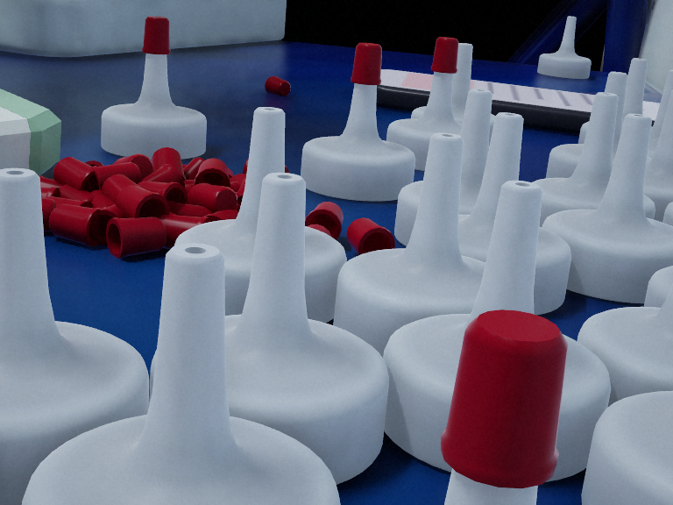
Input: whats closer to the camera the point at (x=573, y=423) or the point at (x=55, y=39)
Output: The point at (x=573, y=423), I think.
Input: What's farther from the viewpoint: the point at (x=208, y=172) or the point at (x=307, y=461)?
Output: The point at (x=208, y=172) is the farther one.
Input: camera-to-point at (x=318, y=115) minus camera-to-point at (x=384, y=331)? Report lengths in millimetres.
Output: 228 mm, approximately.
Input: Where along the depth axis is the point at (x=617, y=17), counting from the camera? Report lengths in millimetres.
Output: Depth: 635 mm.
